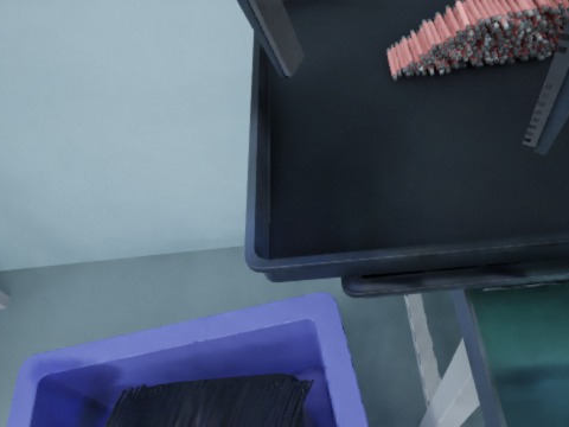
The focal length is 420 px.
Along the camera's viewing axis, point (14, 341) is 1156 mm out.
The segment joining point (317, 222) and point (39, 295) has a length of 1234 mm.
When point (39, 295) and point (317, 222) are compared by distance to the camera, the closer is point (317, 222).
Point (352, 174) appears at a camera distance of 292 mm.
Of the two, point (125, 290) and point (494, 76), the one nearest the camera is point (494, 76).
The segment joining point (14, 341) and point (494, 76) has a length of 1312 mm.
From the look of it, point (315, 235) is 268 mm from the camera.
